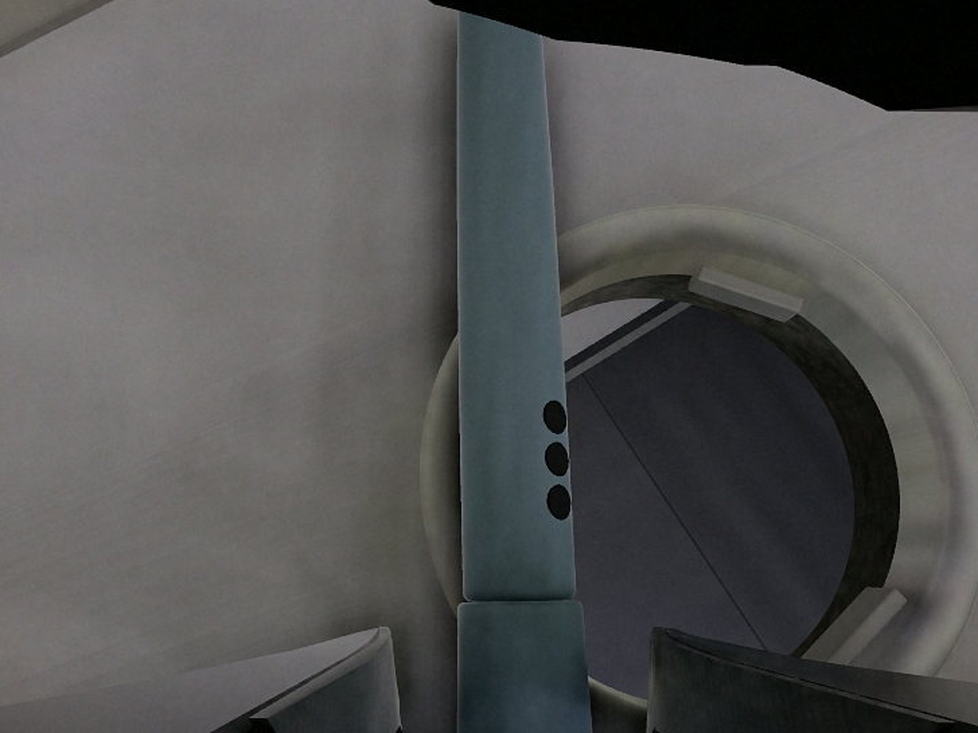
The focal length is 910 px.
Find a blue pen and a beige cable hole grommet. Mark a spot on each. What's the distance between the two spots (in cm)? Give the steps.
Blue pen: at (511, 518), depth ≈ 9.4 cm
Beige cable hole grommet: at (887, 622), depth ≈ 10.8 cm
Offset in the image plane ≈ 4.8 cm
Depth offset = 10.8 - 9.4 = 1.4 cm
Straight-line distance = sqrt(offset in the image plane^2 + depth offset^2) = sqrt(4.8^2 + 1.4^2) = 5.0 cm
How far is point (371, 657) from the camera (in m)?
0.074
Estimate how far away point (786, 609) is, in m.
0.833
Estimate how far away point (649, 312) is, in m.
0.814
